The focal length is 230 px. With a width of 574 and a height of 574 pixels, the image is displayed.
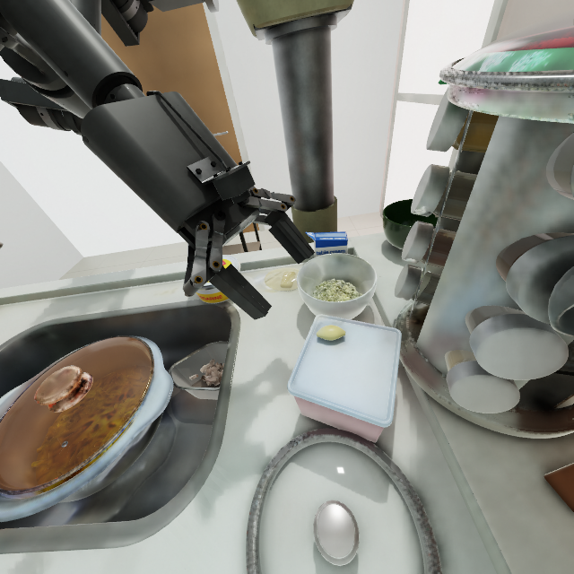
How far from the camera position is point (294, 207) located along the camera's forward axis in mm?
774

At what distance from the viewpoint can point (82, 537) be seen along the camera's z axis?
0.757 ft

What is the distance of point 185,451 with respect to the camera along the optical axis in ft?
1.326

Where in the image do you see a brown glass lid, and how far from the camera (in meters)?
(95, 384), 0.392 meters

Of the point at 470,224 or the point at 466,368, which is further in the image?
the point at 466,368

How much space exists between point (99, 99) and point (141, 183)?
8.2 centimetres

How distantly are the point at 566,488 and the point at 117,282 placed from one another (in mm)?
747

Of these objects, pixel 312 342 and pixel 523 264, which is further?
pixel 312 342

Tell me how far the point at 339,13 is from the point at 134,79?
1.768 feet

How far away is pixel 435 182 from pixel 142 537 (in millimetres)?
435

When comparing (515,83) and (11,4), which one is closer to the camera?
(515,83)

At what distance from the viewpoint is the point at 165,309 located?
18.85 inches

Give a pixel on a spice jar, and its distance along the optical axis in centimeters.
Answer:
(507,337), 15.1 centimeters

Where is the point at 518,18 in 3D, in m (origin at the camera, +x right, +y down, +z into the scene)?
(0.911, -1.055, 0.908)

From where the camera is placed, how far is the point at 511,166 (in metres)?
0.132

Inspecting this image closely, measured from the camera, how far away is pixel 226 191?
187mm

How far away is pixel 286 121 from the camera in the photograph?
23.74 inches

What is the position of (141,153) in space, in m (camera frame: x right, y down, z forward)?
(-0.110, -0.100, 0.174)

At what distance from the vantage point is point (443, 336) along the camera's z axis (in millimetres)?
227
